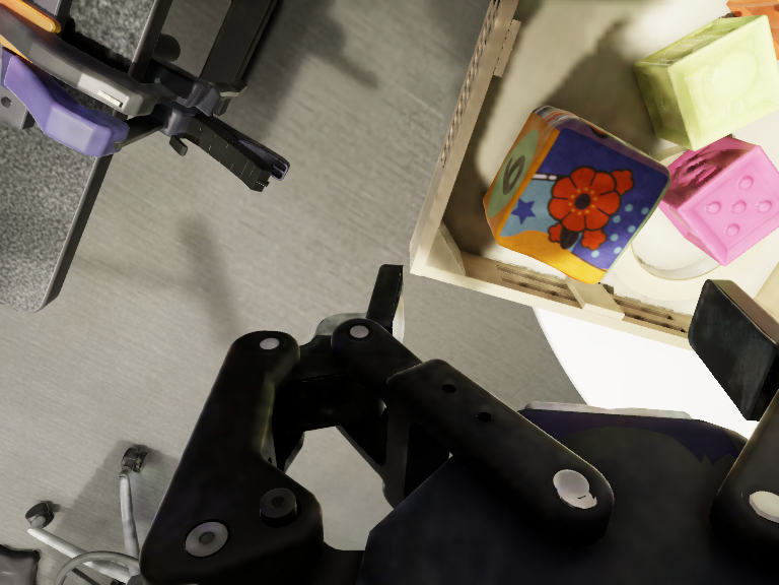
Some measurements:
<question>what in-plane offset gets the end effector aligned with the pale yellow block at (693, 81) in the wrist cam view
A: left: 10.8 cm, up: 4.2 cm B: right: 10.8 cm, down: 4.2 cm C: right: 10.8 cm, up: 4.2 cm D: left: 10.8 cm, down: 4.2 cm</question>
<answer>C</answer>
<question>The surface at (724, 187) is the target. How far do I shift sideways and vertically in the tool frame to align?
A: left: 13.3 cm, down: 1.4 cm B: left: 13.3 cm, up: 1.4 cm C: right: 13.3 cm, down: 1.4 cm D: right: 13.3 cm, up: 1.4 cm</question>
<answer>C</answer>
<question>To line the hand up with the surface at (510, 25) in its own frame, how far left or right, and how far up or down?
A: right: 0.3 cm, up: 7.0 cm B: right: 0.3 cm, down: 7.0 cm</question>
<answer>A</answer>
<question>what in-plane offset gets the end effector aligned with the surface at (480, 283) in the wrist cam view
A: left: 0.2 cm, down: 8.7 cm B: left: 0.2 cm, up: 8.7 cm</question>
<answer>A</answer>
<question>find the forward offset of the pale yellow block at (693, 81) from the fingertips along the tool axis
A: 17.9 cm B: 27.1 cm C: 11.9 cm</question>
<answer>A</answer>
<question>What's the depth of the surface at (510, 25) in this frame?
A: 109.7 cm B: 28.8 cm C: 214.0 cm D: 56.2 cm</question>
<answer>B</answer>
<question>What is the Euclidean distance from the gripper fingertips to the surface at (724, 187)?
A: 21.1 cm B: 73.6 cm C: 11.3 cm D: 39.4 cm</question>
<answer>A</answer>
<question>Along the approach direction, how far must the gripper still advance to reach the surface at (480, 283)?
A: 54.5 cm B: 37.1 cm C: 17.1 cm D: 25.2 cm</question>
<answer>C</answer>
